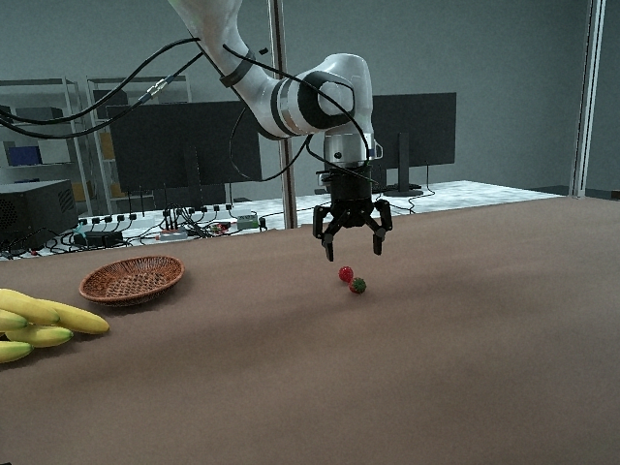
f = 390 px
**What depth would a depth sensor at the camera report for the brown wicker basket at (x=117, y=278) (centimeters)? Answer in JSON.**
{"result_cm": 93.4}

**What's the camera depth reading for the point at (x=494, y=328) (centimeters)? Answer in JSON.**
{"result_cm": 61.1}

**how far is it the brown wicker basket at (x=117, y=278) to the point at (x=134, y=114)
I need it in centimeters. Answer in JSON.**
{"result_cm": 91.8}

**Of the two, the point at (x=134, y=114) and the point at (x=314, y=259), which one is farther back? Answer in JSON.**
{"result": "point at (x=134, y=114)"}

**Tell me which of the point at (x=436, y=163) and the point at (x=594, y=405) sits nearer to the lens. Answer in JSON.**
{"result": "point at (x=594, y=405)"}

